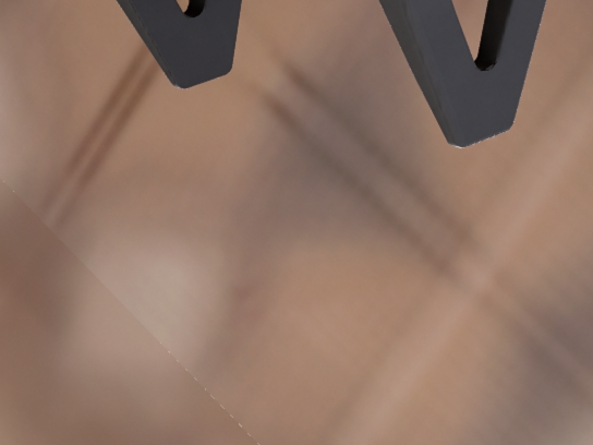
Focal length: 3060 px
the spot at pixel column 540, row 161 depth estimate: 1.31 m
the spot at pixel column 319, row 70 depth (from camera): 1.37 m
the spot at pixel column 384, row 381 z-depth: 1.36 m
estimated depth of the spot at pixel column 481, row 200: 1.32 m
